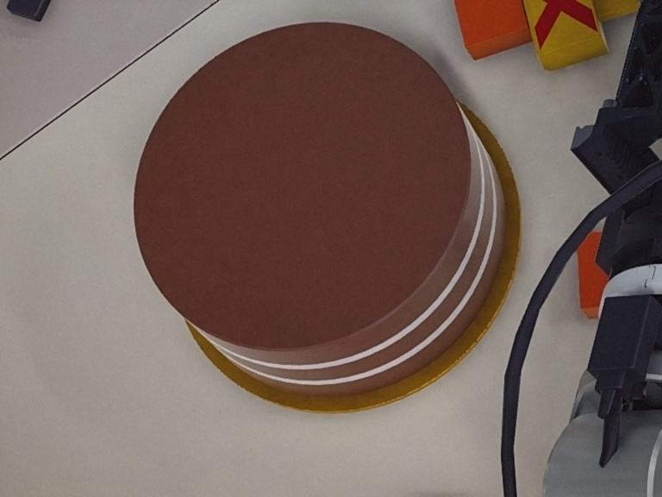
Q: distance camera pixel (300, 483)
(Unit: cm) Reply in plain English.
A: From the lens, pixel (300, 483) is about 99.1 centimeters away.
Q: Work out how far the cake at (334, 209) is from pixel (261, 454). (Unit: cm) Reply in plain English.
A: The actual distance between the cake at (334, 209) and pixel (261, 454) is close to 11.5 centimeters.
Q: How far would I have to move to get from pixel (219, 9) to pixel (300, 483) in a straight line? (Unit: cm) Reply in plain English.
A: The real-world distance between pixel (219, 9) and pixel (300, 483) is approximately 22.4 centimeters.
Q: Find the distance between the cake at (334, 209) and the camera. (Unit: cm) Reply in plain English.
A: Measured from the camera, the cake at (334, 209) is 95.3 centimeters away.
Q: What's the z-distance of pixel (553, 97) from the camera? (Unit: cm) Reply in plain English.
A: From the lens, pixel (553, 97) is about 101.8 centimeters away.
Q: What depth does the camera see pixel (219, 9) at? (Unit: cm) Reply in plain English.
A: Measured from the camera, pixel (219, 9) is 107.9 centimeters away.
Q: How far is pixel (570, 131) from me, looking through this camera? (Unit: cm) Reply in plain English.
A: The distance between the camera and pixel (570, 131) comes out to 101.1 centimeters.
